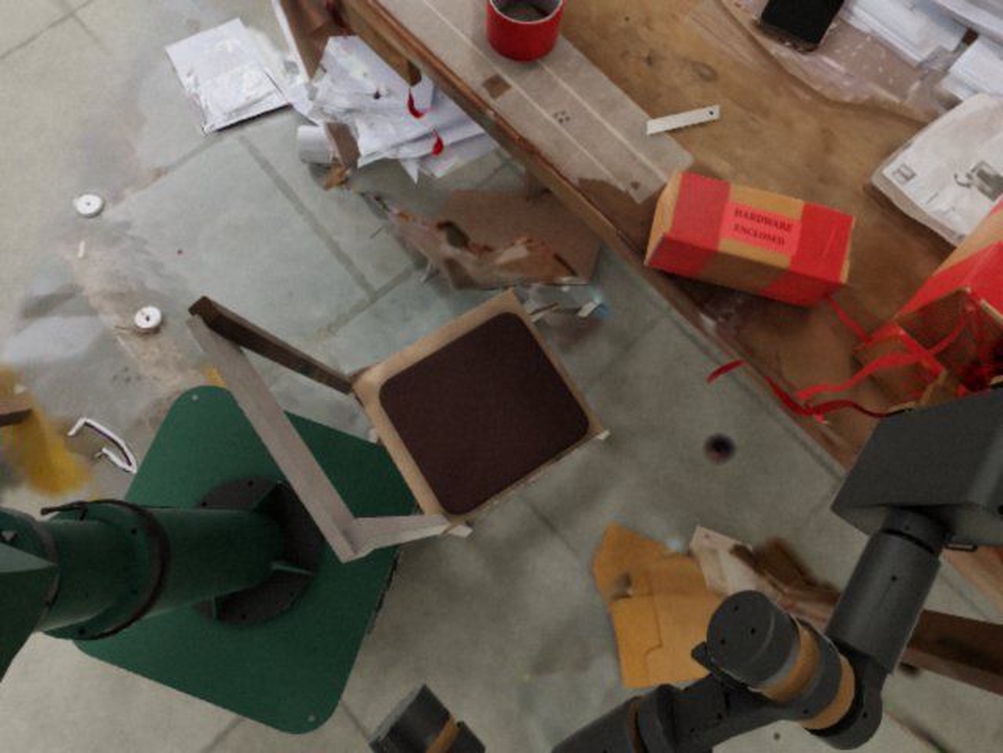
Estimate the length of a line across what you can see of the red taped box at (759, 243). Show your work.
Real span: about 19.5 cm
Opposite edges: (656, 207), (847, 274)
Apparent span = sqrt((847 - 656)^2 + (274 - 207)^2) = 202 px
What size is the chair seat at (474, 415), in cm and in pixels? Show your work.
Real span: about 25.9 cm
Opposite edges: (412, 456), (554, 365)
Apparent span = sqrt((554 - 412)^2 + (456 - 365)^2) = 169 px
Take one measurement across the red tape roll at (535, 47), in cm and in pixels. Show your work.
Real span: about 8.5 cm
Opposite edges: (485, 30), (559, 30)
Apparent span = 559 - 485 = 74 px
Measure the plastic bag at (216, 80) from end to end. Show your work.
Real span: about 21.6 cm
Opposite edges: (188, 94), (263, 59)
Apparent span = sqrt((263 - 188)^2 + (94 - 59)^2) = 83 px
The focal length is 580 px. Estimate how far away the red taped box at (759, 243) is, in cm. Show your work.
Distance = focal length * real span / apparent span = 580 * 19.5 / 202 = 56.0 cm
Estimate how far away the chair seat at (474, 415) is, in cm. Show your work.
Distance = focal length * real span / apparent span = 580 * 25.9 / 169 = 88.9 cm
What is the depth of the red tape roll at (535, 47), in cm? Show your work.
Distance = focal length * real span / apparent span = 580 * 8.5 / 74 = 66.6 cm
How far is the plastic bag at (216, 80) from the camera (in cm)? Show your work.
Distance = focal length * real span / apparent span = 580 * 21.6 / 83 = 150.9 cm
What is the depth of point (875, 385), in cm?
60.9
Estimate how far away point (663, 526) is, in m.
1.322
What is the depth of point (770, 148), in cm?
67.3
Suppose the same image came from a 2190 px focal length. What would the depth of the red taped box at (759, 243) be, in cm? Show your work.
Distance = focal length * real span / apparent span = 2190 * 19.5 / 202 = 211.4 cm
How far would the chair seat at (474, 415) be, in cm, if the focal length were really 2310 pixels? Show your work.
Distance = focal length * real span / apparent span = 2310 * 25.9 / 169 = 354.0 cm
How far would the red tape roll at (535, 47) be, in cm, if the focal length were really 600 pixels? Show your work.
Distance = focal length * real span / apparent span = 600 * 8.5 / 74 = 68.9 cm
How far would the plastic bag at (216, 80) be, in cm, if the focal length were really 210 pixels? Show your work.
Distance = focal length * real span / apparent span = 210 * 21.6 / 83 = 54.7 cm
